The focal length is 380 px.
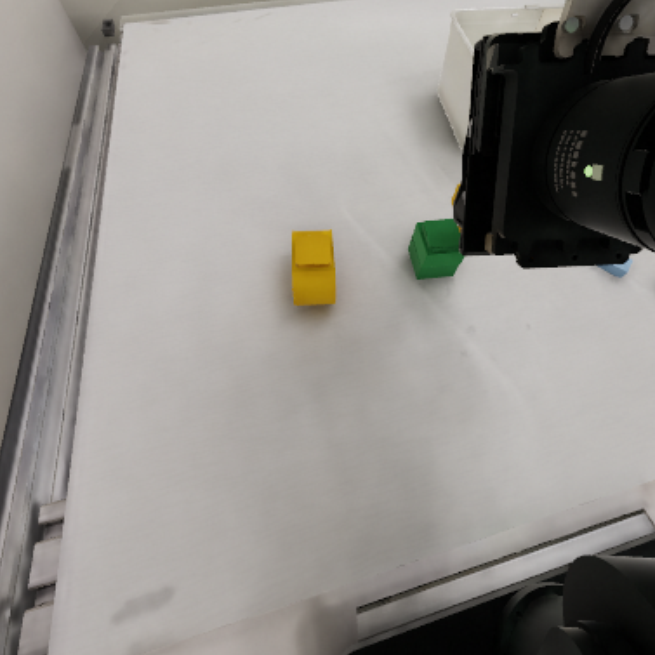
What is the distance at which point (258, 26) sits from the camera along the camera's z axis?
47.3cm

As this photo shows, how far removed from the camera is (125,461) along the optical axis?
0.882 feet

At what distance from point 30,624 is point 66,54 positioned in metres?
0.635

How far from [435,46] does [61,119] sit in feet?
1.692

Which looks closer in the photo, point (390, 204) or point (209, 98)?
point (390, 204)

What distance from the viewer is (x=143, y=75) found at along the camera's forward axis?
1.389 feet

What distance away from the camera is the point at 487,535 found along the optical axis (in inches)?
10.18

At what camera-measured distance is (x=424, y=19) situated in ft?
1.591

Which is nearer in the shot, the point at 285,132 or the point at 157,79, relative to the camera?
the point at 285,132

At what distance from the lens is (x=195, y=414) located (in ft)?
0.916

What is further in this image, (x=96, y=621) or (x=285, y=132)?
(x=285, y=132)

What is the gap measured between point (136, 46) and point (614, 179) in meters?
0.615

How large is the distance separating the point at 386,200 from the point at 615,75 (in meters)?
0.233

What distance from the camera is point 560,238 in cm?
16.0

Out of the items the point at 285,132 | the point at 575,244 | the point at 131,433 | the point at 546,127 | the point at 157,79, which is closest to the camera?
the point at 546,127

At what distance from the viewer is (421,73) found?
43.1cm

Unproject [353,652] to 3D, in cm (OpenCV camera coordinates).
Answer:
(1.1, 13.7, 21.8)

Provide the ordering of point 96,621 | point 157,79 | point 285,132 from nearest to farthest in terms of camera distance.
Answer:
point 96,621 < point 285,132 < point 157,79

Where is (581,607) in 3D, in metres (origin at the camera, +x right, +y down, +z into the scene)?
(0.078, 0.079, 0.145)

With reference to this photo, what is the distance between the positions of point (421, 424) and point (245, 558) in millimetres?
129

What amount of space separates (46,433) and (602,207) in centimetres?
35.7

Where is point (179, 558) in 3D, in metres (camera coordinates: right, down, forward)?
(-0.084, 0.118, 0.253)

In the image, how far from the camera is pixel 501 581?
255mm
